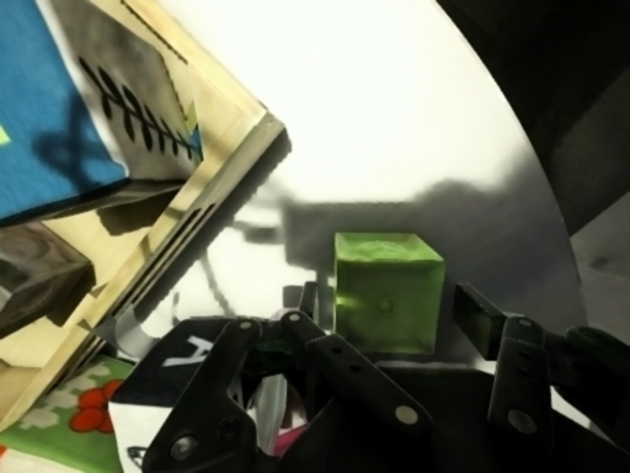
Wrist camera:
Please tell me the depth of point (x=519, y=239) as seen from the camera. It's 18.5cm away.
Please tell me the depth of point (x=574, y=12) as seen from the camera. It's 75.7cm away.
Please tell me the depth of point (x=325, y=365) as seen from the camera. It's 8.1cm away.
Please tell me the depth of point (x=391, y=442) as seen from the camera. It's 6.0cm away.
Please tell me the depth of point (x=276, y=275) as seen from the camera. It's 20.1cm away.
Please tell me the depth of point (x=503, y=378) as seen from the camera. It's 7.4cm away.
